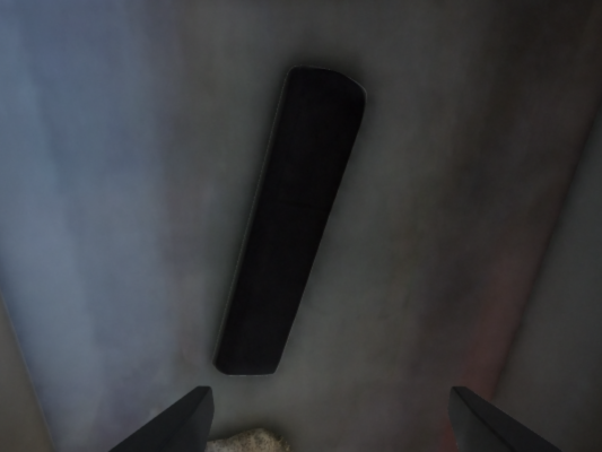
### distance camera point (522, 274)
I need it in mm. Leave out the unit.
339

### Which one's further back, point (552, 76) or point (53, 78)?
point (552, 76)

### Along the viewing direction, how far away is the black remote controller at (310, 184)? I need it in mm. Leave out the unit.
212

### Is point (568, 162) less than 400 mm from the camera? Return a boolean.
True

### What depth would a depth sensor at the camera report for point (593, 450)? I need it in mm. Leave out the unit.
307

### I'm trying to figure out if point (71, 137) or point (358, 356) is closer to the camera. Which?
point (71, 137)

